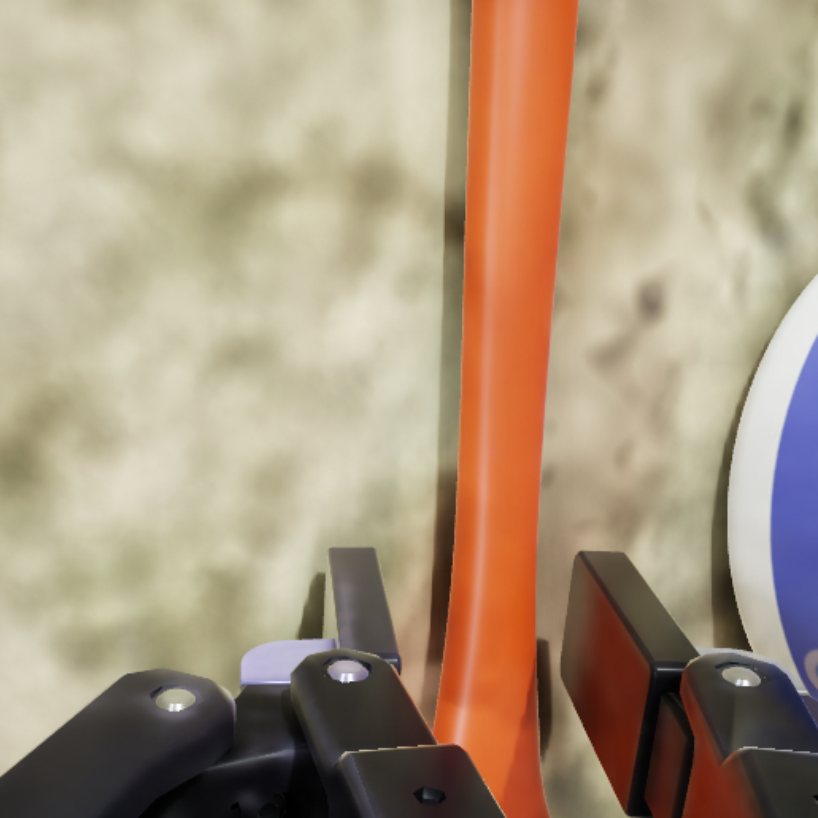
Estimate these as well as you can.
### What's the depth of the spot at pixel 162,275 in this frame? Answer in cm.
16 centimetres, roughly.

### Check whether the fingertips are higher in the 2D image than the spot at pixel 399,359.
No.

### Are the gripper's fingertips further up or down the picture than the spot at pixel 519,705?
The gripper's fingertips are further up in the picture.

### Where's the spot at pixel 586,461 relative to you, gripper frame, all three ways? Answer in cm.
Estimate: 2 centimetres right, 1 centimetre up and 2 centimetres forward.

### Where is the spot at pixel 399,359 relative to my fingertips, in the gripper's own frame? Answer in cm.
The hand-frame displacement from the fingertips to the spot at pixel 399,359 is 1 centimetre left, 3 centimetres up and 2 centimetres forward.

